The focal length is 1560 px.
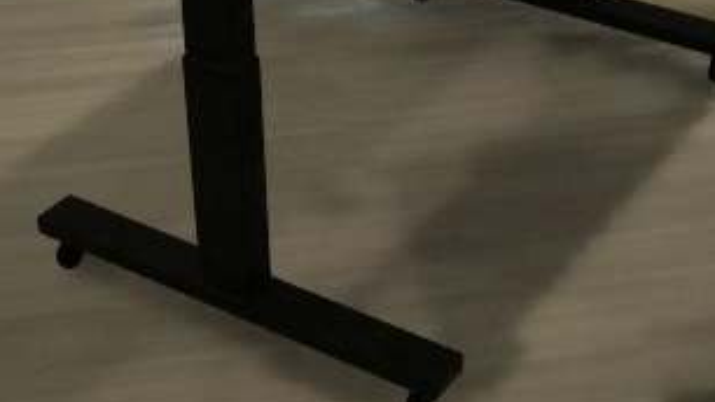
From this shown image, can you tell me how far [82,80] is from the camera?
8.489ft

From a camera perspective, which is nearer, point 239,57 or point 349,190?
point 239,57

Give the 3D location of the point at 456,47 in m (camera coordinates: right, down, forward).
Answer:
(0.169, -0.261, 2.658)

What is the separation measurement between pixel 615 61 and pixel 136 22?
840 millimetres

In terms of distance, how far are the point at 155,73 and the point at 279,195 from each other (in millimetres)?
428

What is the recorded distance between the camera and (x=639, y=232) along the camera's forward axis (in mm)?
2206

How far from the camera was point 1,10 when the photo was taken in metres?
2.802

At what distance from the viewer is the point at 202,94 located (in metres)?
1.822

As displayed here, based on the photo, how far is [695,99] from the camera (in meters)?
2.503

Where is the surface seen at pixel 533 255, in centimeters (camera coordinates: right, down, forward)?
(24.3, 7.5, 216.5)

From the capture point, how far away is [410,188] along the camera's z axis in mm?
2308

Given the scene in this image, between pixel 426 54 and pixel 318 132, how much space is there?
0.984 feet

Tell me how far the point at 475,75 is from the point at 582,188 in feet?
1.186

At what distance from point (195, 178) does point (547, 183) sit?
0.629m

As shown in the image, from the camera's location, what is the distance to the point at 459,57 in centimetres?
263.1

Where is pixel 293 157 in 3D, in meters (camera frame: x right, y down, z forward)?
(-0.098, -0.066, 2.381)

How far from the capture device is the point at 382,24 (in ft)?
8.964

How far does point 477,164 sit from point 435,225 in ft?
0.562

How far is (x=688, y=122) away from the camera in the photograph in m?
2.445
